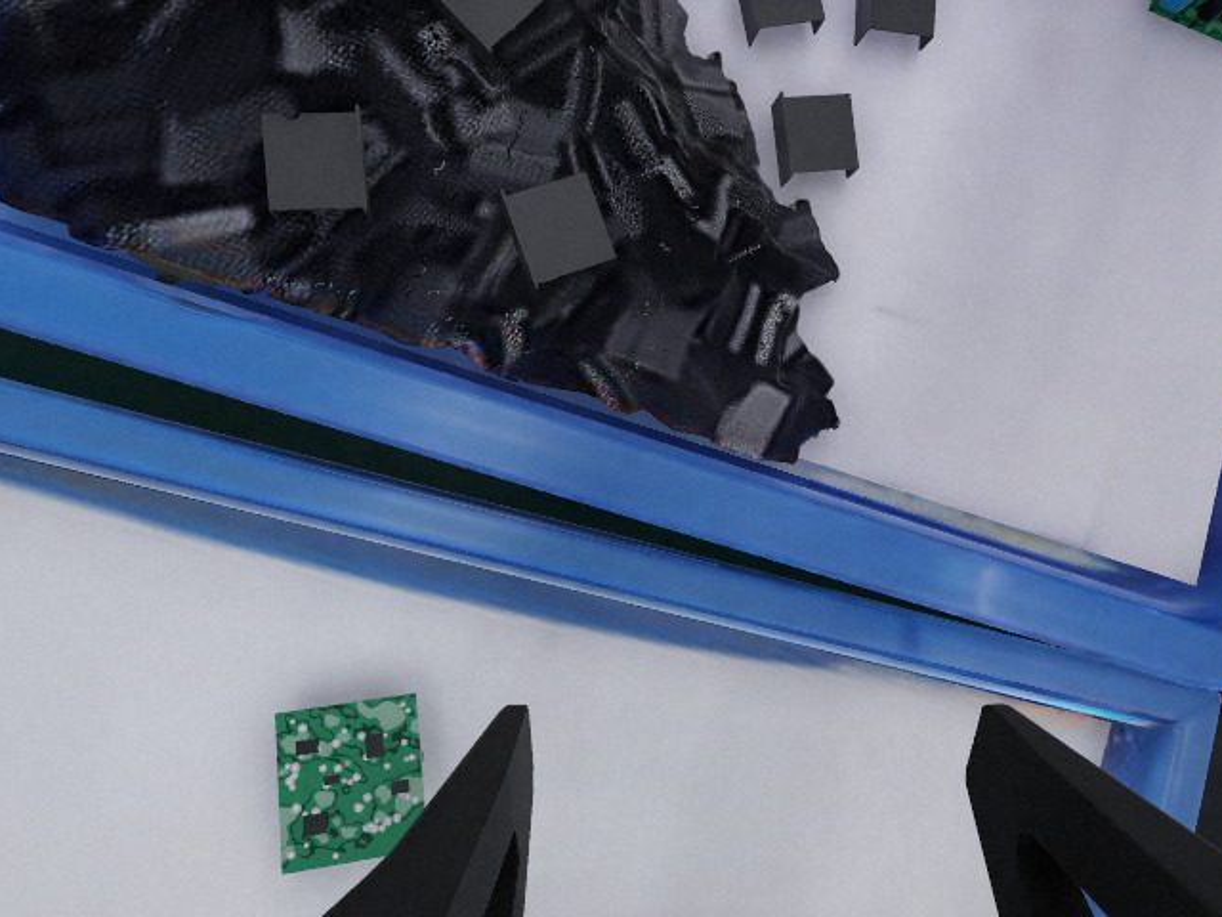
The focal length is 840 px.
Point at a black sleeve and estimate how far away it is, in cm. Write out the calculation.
Pixel: (820, 146)
Edge pixels: (775, 140), (855, 130)
Apparent span = sqrt((855 - 775)^2 + (140 - 130)^2) = 81 px
Physical span ≈ 2.2 cm
Distance from the camera = focal length * physical span / apparent span = 840 * 2.2 / 81 = 22.8 cm
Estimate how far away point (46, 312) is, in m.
0.176
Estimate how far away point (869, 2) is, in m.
0.233
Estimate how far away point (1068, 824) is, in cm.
8.6
